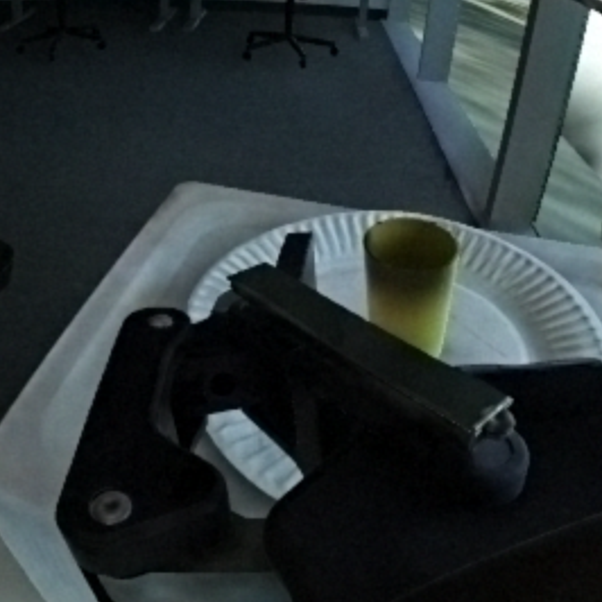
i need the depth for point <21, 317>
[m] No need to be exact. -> About 1.57 metres.
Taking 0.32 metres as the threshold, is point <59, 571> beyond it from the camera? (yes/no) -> No.
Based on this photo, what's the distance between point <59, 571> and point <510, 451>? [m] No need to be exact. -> About 0.25 metres.
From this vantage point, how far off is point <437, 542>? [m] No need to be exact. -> About 0.07 metres.
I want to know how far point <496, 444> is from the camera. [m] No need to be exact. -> About 0.07 metres.
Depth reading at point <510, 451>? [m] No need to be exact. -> About 0.07 metres.
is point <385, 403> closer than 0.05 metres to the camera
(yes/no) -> No.
